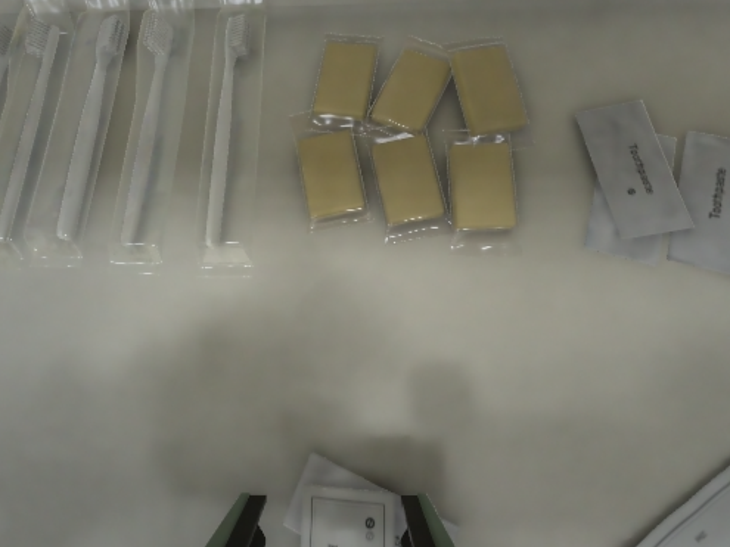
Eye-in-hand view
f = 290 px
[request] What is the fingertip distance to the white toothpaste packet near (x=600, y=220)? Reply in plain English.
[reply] approx 212 millimeters
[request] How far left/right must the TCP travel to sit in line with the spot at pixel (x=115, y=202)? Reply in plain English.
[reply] 150 millimeters to the left to line up with the spot at pixel (x=115, y=202).
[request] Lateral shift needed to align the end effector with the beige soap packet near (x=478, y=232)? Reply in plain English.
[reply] Approximately 81 millimeters to the right.
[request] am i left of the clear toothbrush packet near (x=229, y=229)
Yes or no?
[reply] no
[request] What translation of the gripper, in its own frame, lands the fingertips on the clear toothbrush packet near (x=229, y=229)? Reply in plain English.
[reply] In the end effector's own frame, reaching the clear toothbrush packet near (x=229, y=229) takes a move of 64 millimeters to the left, 139 millimeters up and 26 millimeters forward.
